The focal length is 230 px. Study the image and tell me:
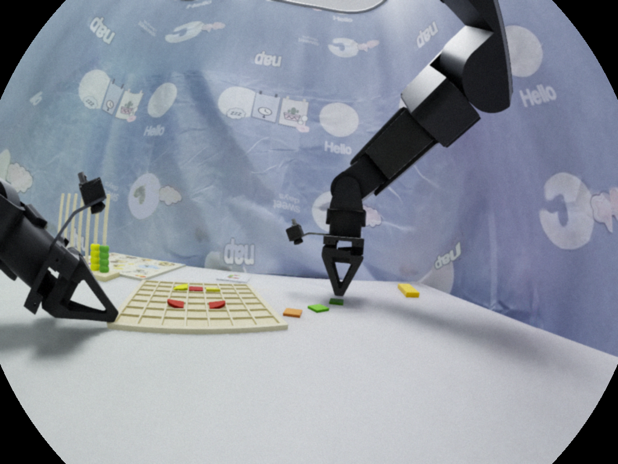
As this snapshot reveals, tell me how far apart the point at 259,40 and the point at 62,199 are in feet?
2.608

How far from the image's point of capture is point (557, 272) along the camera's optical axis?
0.220 m

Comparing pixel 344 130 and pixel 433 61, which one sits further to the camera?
pixel 344 130

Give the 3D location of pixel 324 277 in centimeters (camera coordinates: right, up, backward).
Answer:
(4.2, -12.3, -62.6)

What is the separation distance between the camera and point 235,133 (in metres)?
0.576

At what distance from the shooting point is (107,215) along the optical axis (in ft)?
1.087

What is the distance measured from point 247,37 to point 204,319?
2.924 ft

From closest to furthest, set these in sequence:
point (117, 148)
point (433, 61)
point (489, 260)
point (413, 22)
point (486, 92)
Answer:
point (486, 92) → point (433, 61) → point (489, 260) → point (413, 22) → point (117, 148)

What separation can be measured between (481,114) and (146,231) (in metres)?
0.932

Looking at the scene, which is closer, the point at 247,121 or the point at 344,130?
the point at 247,121

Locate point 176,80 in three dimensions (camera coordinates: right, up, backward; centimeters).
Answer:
(-43.2, 49.5, -55.4)

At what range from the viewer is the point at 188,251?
0.600 meters

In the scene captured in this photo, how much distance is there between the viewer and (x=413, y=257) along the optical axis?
2.073ft

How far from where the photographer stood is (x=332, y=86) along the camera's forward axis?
68.9 centimetres

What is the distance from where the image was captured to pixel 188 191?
0.581m

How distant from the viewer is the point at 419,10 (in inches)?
16.82

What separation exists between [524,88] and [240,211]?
2.295 ft
